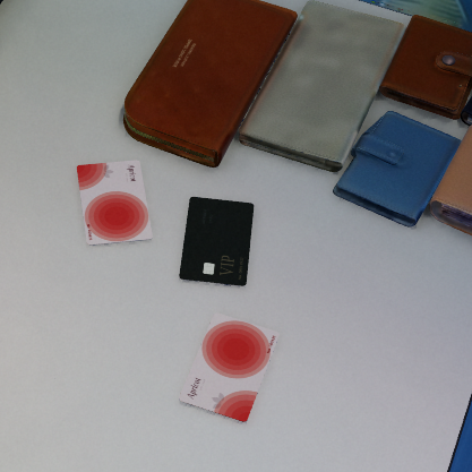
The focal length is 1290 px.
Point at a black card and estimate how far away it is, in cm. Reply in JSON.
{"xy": [223, 250], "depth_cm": 105.3}
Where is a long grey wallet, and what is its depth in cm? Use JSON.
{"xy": [308, 69], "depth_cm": 116.2}
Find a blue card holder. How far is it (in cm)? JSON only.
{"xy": [388, 149], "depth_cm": 110.8}
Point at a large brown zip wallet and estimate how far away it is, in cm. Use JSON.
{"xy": [183, 109], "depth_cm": 111.8}
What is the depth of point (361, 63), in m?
1.166
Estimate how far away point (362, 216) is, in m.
1.082
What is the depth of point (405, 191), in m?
1.086
